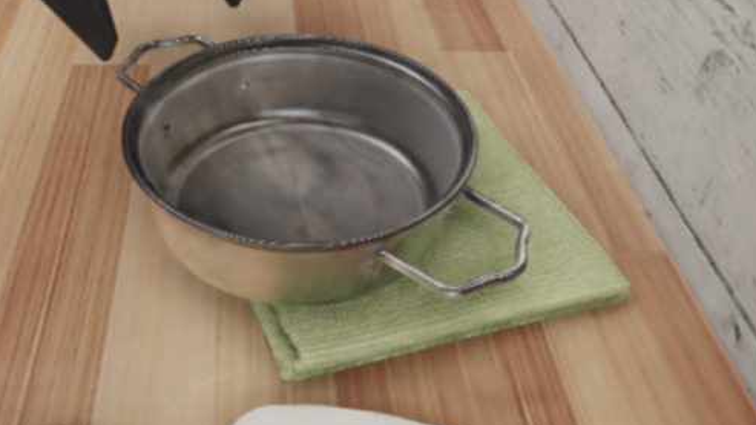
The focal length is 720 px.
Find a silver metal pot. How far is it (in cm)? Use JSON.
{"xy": [305, 148], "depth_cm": 24.2}
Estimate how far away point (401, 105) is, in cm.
23.3
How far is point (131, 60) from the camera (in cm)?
23.2
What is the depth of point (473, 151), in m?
0.195
